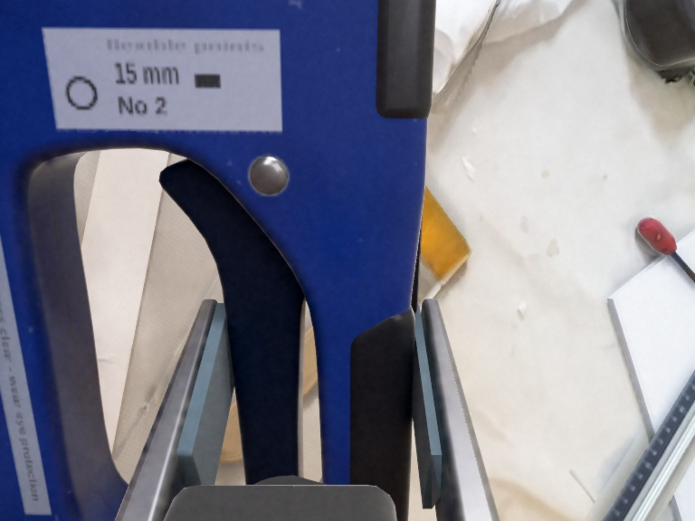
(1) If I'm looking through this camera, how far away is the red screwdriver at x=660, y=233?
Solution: Along the camera's viewing axis, the red screwdriver at x=660, y=233 is 35.7 centimeters out.
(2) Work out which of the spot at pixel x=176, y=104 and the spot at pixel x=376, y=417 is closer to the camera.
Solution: Weighing the spot at pixel x=176, y=104 against the spot at pixel x=376, y=417 for camera distance, the nearer is the spot at pixel x=176, y=104.
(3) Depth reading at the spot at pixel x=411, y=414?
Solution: The range from the camera to the spot at pixel x=411, y=414 is 13.4 centimeters.
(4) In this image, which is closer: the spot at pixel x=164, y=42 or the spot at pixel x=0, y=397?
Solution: In this photo, of the spot at pixel x=164, y=42 and the spot at pixel x=0, y=397, the one closer to the camera is the spot at pixel x=164, y=42.
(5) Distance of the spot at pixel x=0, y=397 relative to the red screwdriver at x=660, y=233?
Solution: Measured point to point, the red screwdriver at x=660, y=233 and the spot at pixel x=0, y=397 are 36.4 centimeters apart.
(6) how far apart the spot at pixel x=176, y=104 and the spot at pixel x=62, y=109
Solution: The Euclidean distance from the spot at pixel x=176, y=104 to the spot at pixel x=62, y=109 measures 2.3 centimeters.
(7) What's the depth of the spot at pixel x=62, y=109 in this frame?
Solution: The distance between the camera and the spot at pixel x=62, y=109 comes out to 11.3 centimeters.
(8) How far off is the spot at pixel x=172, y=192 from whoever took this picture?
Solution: The spot at pixel x=172, y=192 has a depth from the camera of 12.3 centimeters.
